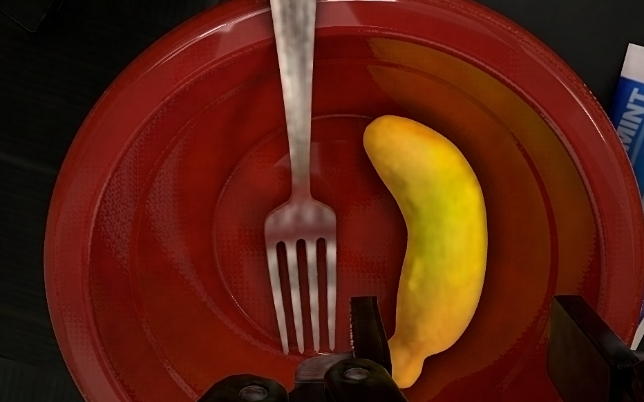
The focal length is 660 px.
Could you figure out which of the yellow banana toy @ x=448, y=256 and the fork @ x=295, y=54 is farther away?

The yellow banana toy.

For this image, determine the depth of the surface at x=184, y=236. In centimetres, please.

22.6 cm.

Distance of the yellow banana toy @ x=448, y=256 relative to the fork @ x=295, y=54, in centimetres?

8.4 cm.

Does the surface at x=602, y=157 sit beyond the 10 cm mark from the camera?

Yes.

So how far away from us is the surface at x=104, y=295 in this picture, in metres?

0.197 m.

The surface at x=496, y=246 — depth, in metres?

0.228 m.

